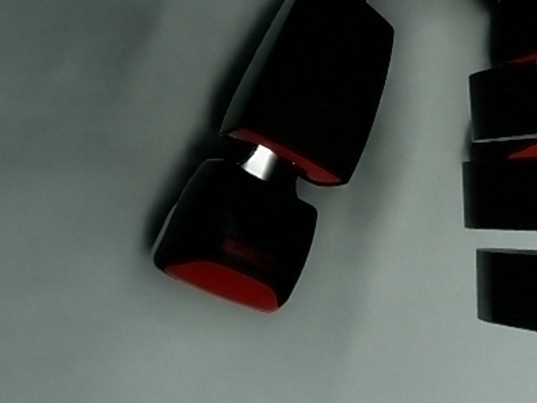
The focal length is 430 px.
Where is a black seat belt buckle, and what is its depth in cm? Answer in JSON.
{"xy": [292, 71], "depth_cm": 15.5}
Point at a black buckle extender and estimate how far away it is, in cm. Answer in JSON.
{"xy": [224, 251], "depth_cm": 14.8}
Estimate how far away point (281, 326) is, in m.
0.19
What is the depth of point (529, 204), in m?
0.14
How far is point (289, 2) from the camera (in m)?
0.17
